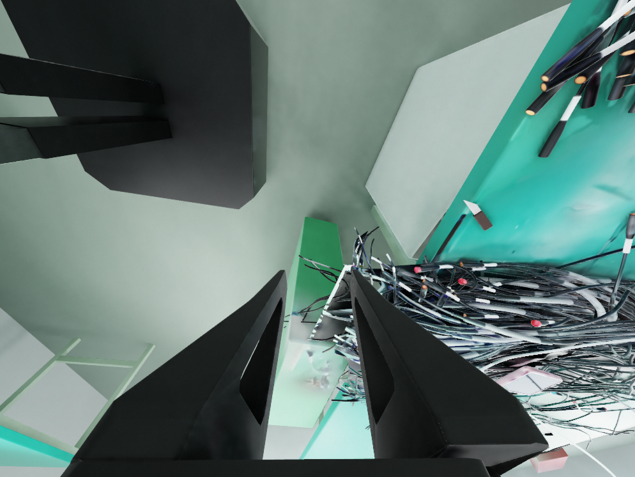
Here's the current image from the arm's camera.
- point (187, 109) depth estimate: 23.4 in
- more remote of point (565, 59) and point (130, 183): Point (130, 183)
- distance between point (187, 109) and point (377, 354): 31.8 in
- point (377, 354) camera distance: 3.4 in
- point (89, 463) camera range: 1.2 in
- line length point (89, 463) to point (576, 63): 12.4 in
- depth of point (268, 312): 3.0 in
